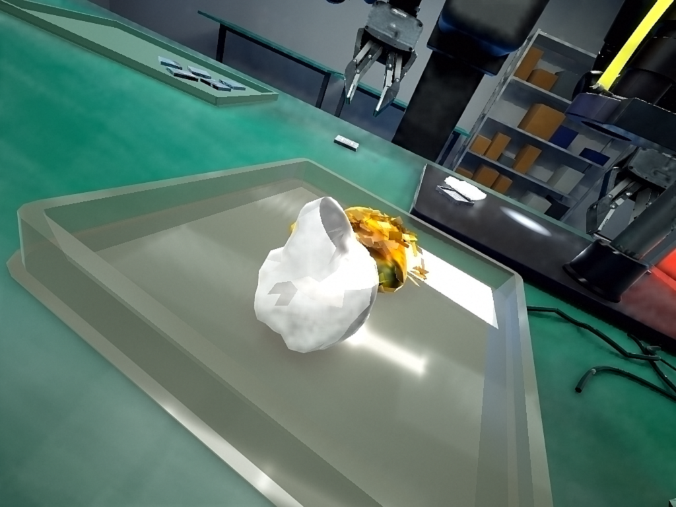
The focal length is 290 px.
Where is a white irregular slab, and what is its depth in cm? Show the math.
Position in the image: (468, 189)
Opposite edges: (448, 177), (482, 199)
Span in the image = sqrt((482 - 448)^2 + (199 - 177)^2) = 40 px
True span ≈ 5.9 cm
Distance from the camera = focal length * true span / span in the image = 290 * 5.9 / 40 = 42.8 cm
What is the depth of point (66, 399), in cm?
8.2
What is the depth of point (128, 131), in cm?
22.7
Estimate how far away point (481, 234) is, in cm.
29.5
